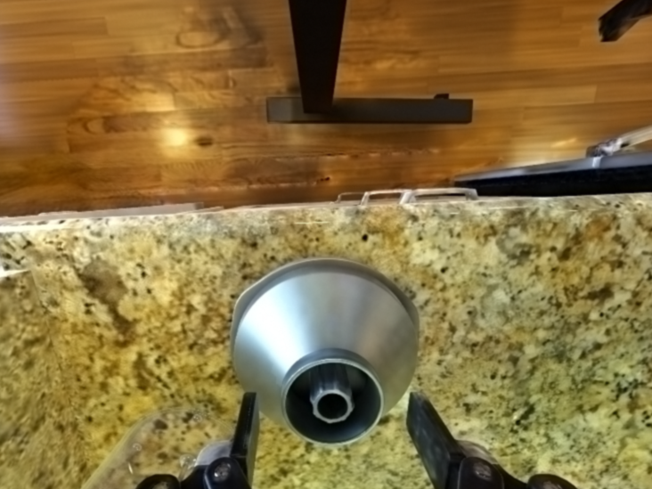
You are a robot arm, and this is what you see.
Is the point at (617, 424) located on the left relative to the gripper in this image? Return JSON.
=> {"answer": false}
Could you tell me how far to the left or right the point at (651, 351) is from the fingers in mm? Return JSON. Positive means right.
=> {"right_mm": 274}
Say whether the point at (272, 273) is less than 35 millimetres from the pincer tips. Return JSON.
=> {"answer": false}
How far above or below the gripper's pointing line does the point at (617, 424) sit in the in-hand camera in mm? Return JSON. Count up as positive.
=> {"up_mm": -96}
How much more must the gripper move forward for its fingers to be level with the point at (651, 351) in mm? Return JSON.
=> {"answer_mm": 85}
